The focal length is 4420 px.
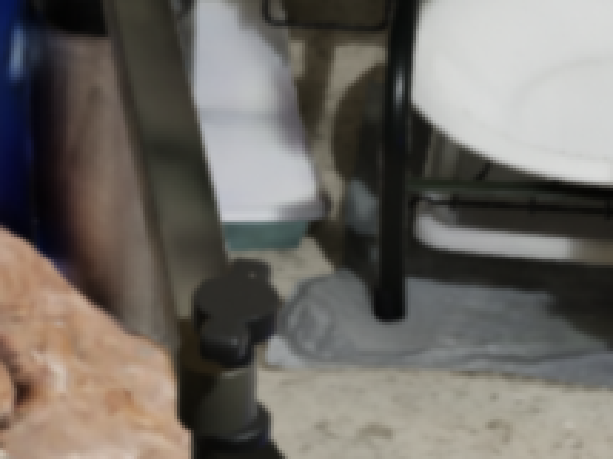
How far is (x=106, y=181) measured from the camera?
2101 millimetres

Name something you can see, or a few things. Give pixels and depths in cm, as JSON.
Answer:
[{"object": "white dish", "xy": [603, 29], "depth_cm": 229.7}]

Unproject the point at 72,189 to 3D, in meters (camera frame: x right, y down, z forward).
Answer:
(-0.111, -0.019, 2.109)

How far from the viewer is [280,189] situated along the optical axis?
225.8 cm

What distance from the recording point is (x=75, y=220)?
211.8cm

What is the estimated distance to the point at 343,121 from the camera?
7.758ft

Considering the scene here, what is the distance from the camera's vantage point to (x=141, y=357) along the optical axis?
6.907 feet

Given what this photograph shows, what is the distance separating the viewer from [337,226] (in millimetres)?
2276

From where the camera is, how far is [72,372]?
207.4 cm

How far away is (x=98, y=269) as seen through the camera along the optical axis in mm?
2130

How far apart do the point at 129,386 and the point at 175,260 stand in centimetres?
84.5

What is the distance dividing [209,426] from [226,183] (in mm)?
1058

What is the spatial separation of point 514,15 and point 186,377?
110.5cm

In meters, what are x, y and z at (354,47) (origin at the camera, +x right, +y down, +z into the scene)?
(0.027, -0.100, 2.431)

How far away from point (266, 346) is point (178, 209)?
91.9cm
